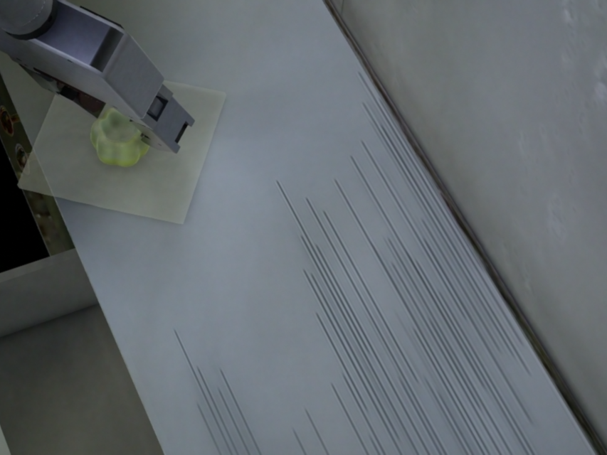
Input: camera to point (x=582, y=436) distance pls
(in m) Digits only.
Output: 1.24
Input: What distance is point (x=50, y=331) from the camera at? (in m) Digits only.
Output: 1.44
Input: So which is further, point (x=162, y=419) or point (x=228, y=2)?
Output: point (x=228, y=2)
